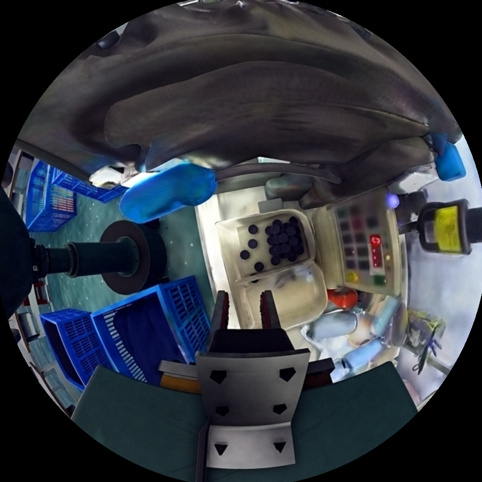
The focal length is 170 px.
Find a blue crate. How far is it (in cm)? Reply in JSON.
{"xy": [176, 339], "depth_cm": 61.0}
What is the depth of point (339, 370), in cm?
27.4
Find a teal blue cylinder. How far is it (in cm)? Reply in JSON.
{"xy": [375, 328], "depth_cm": 28.7}
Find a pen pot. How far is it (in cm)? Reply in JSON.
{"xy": [413, 320], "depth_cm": 25.7}
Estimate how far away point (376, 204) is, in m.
0.124
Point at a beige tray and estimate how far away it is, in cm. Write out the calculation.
Location: (306, 289)
Endpoints: (227, 277), (319, 254)
Size in pixels = √((319 - 227)² + (277 - 254)²) = 95 px
Physical size ≈ 13.6 cm
Distance = focal length · physical size / size in pixels = 170 · 13.6 / 95 = 24.3 cm
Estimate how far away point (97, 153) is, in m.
0.069
